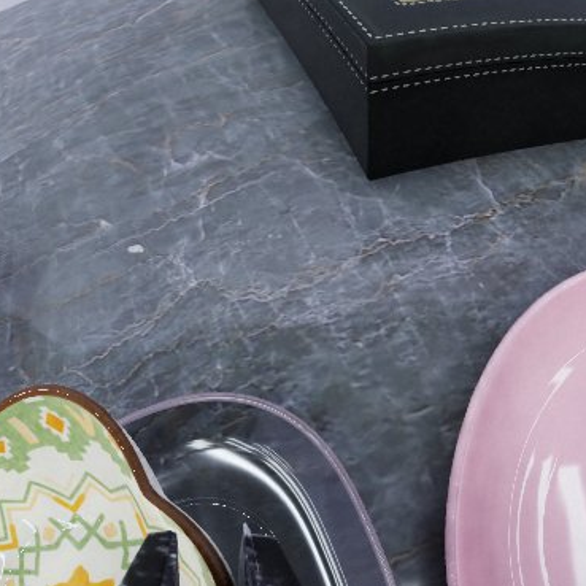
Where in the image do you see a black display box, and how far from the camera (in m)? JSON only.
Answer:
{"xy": [555, 10], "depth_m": 0.181}

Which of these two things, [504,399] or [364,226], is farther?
[364,226]

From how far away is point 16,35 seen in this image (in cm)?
37.0

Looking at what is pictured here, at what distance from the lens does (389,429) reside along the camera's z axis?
0.604 ft

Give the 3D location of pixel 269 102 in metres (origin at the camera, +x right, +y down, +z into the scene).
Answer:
(-0.010, -0.107, 0.275)

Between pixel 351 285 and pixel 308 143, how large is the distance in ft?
0.280

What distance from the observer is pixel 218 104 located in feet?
0.915

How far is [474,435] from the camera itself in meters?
0.159

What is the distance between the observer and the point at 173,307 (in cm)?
21.7

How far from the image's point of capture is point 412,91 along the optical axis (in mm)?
195

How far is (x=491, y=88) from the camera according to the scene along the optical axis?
0.202 meters

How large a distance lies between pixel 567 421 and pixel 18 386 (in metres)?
0.234

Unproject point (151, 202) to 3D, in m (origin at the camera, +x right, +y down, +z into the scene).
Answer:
(-0.069, -0.047, 0.248)

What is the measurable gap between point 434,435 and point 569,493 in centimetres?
5.8

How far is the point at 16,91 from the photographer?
0.322 metres

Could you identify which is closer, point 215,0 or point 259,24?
point 259,24

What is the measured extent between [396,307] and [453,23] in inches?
4.63

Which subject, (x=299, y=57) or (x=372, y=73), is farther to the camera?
(x=299, y=57)
